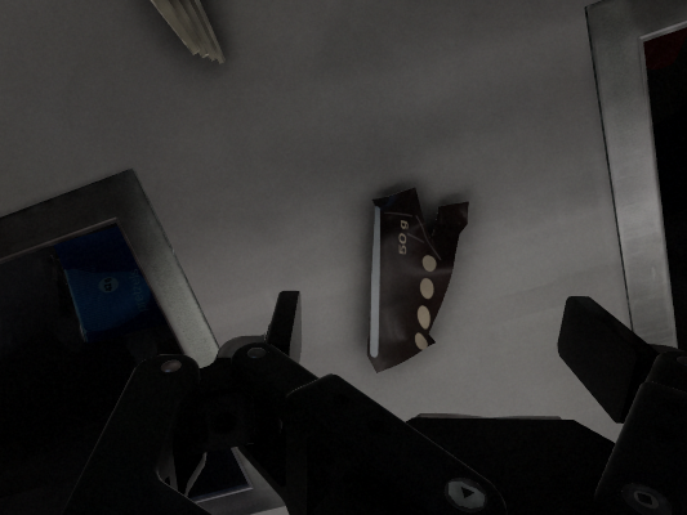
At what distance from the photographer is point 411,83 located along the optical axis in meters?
0.18

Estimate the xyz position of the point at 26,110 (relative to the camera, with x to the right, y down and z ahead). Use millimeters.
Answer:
(-127, -59, 184)

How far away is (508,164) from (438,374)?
0.329ft

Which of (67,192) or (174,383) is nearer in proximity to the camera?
(174,383)

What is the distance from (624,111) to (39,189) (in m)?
0.24

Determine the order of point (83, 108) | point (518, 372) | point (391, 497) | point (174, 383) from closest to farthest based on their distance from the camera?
point (391, 497), point (174, 383), point (83, 108), point (518, 372)

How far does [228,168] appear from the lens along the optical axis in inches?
7.54

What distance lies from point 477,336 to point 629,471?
145 mm

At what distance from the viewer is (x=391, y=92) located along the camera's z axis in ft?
0.60

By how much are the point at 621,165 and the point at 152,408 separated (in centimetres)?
19.0

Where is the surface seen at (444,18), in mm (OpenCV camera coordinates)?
(37, -88, 174)

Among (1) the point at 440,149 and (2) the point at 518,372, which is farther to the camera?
(2) the point at 518,372

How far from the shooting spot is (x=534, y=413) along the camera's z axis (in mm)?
231

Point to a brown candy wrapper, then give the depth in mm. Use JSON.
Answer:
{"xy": [395, 305], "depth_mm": 197}

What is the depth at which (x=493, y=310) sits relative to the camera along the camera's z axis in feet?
0.70

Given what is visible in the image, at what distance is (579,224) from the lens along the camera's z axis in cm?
20.0

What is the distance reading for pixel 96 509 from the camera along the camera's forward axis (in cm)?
6.8

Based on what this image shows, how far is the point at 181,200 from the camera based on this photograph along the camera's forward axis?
0.643ft
